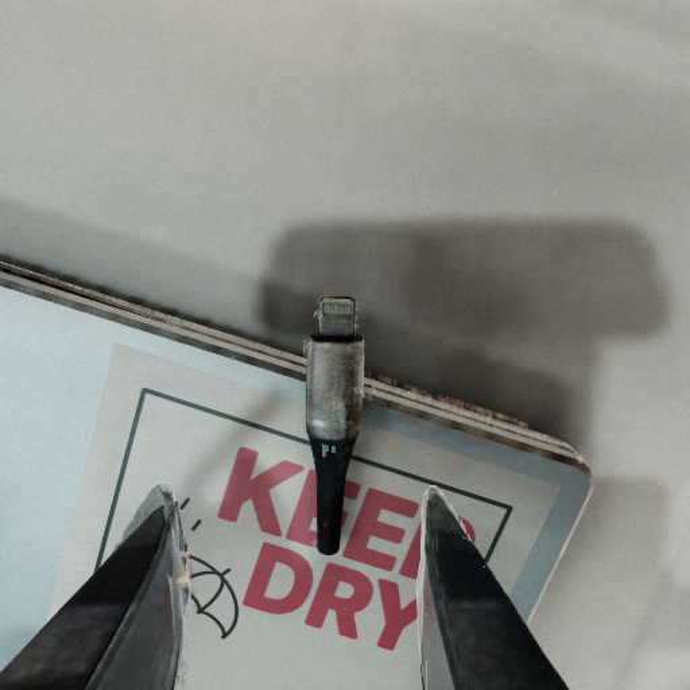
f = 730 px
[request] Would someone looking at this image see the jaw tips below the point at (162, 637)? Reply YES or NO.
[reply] NO
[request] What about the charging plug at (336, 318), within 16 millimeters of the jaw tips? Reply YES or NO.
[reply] NO
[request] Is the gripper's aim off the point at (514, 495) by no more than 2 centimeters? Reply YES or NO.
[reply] NO
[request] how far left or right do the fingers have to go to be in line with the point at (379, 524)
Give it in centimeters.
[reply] 1.3 centimeters to the right
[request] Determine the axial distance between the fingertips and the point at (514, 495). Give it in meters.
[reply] 0.028 meters
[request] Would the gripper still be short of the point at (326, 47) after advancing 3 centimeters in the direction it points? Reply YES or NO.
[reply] YES
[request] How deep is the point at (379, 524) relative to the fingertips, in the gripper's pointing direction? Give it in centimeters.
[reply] 2.7 centimeters
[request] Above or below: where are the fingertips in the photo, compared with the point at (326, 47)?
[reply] below
